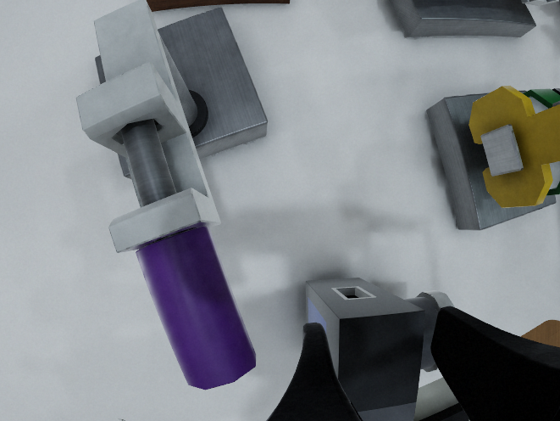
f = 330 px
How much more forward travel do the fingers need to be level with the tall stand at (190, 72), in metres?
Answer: 0.087 metres
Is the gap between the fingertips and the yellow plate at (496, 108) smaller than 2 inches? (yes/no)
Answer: no
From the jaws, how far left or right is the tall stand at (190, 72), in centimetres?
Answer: left: 8.4 centimetres
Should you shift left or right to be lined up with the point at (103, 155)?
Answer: left
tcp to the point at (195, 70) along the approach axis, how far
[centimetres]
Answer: 8.7 centimetres
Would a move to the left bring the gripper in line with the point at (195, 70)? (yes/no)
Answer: yes
